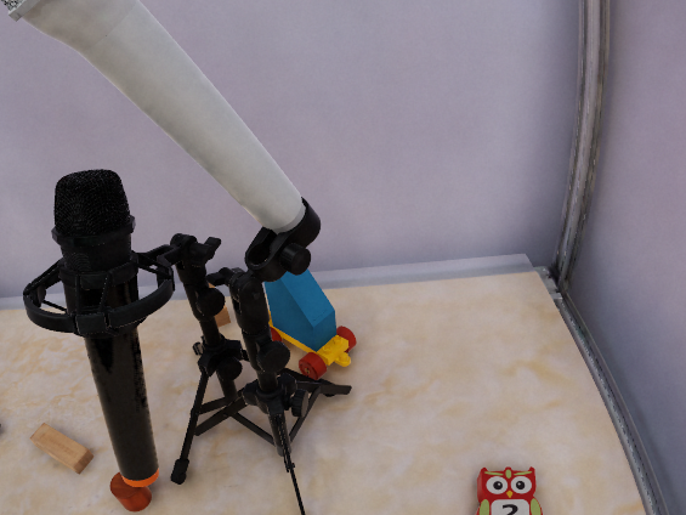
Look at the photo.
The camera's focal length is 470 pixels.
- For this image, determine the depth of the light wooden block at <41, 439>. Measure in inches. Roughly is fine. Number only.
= 15
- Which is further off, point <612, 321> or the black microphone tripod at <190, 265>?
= point <612, 321>
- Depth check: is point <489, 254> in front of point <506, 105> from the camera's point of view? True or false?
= False.
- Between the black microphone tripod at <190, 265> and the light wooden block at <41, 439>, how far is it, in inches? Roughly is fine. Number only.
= 11
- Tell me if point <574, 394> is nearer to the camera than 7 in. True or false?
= False.
